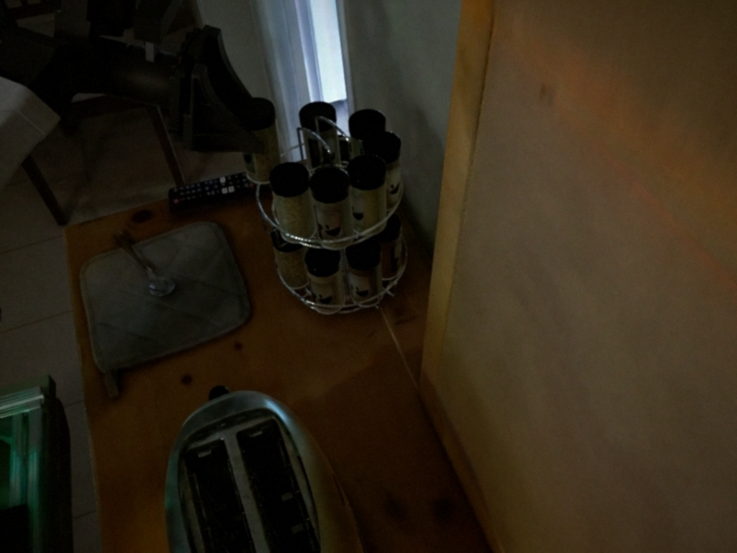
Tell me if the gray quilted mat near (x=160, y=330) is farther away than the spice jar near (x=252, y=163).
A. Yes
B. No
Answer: A
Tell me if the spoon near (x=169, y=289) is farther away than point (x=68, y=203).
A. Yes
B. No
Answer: B
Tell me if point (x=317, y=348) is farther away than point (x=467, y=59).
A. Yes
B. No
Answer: A
